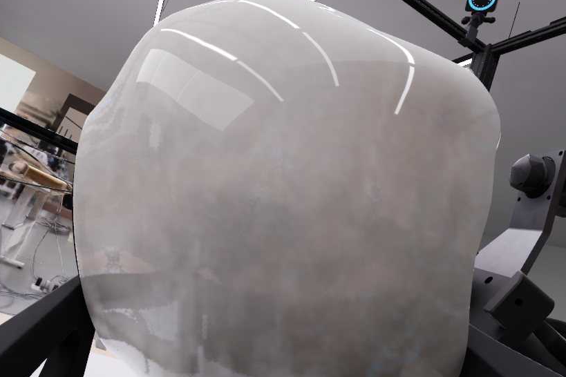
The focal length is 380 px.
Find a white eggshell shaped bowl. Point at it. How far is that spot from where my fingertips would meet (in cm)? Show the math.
Where the fingertips would meet: pixel (239, 290), depth ≈ 10.7 cm
White eggshell shaped bowl: pixel (218, 255), depth ≈ 6.0 cm
Forward = object depth - fingertip depth = 6.0 - 10.7 = -4.7 cm
Right of the fingertips ≈ -0.3 cm
Down from the fingertips ≈ -2.2 cm
Distance = sqrt(forward^2 + right^2 + down^2) = sqrt((-4.7)^2 + (-0.3)^2 + (-2.2)^2) = 5.2 cm
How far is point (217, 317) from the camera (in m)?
0.061
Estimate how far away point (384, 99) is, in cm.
6.5
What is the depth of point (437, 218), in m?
0.062
